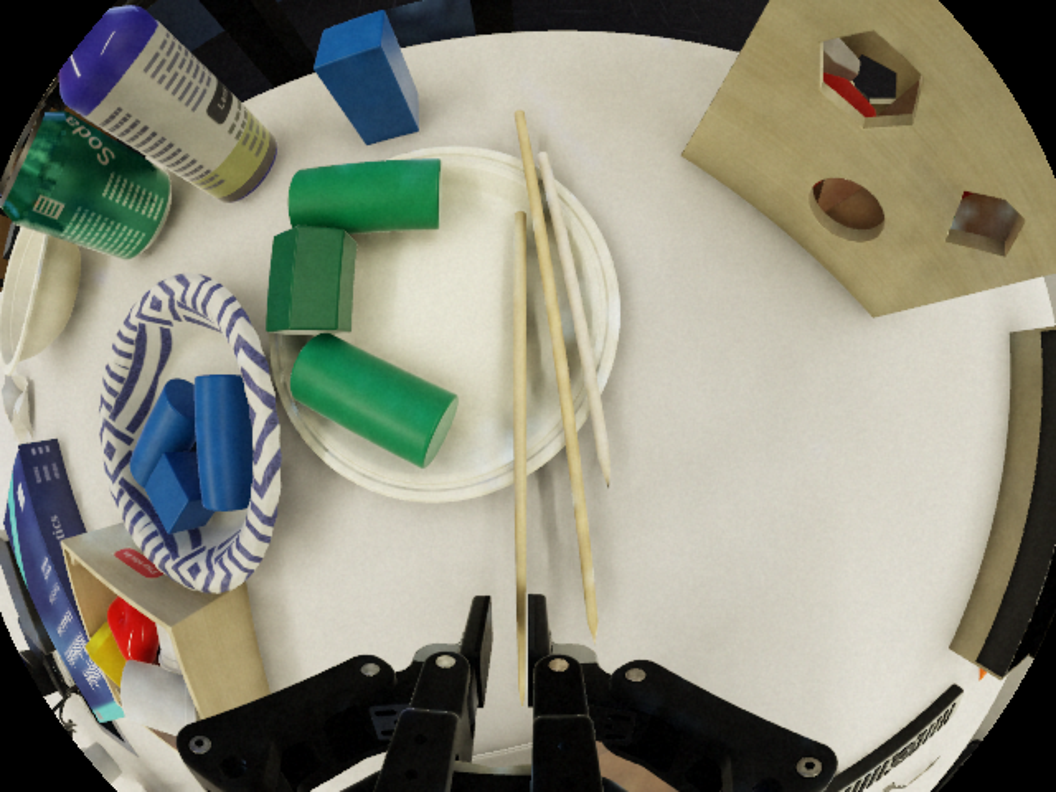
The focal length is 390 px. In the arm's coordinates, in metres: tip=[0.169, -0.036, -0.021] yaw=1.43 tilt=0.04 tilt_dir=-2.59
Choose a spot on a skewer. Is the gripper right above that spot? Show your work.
Skewer: at (522, 294)
Spot straight below the gripper: (514, 582)
Error right in the picture ~ 0.005 m
Error up in the picture ~ 0.116 m
Picture right, in the arm's axes = (cos(yaw), sin(yaw)) = (cos(1.43), sin(1.43)) = (0.140, 0.990)
Picture up, in the arm's axes = (-sin(yaw), cos(yaw)) = (-0.990, 0.140)
Move = error right * picture right + error up * picture up = 0.005 * (0.140, 0.990) + 0.116 * (-0.990, 0.140) = (-0.114, 0.021) m
Target = tip + move = (0.169, -0.036) + (-0.114, 0.021) = (0.055, -0.015) m
Distance to move = sqrt((-0.114)**2 + 0.021**2) = 0.116 m
Lined up (within 0.02 m)? 0.116 >= 0.02, so no
